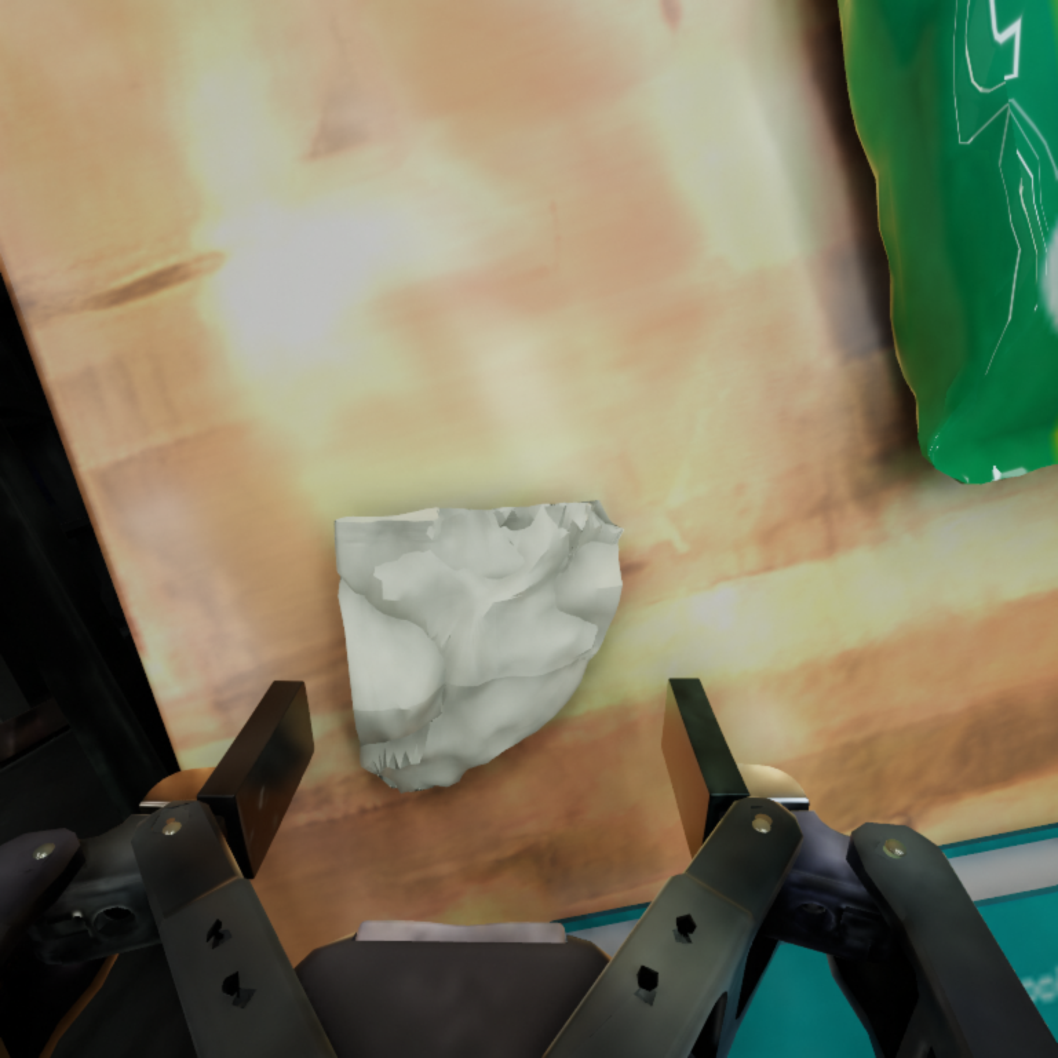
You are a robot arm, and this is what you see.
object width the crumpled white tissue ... 66 mm.
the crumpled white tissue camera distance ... 147 mm.
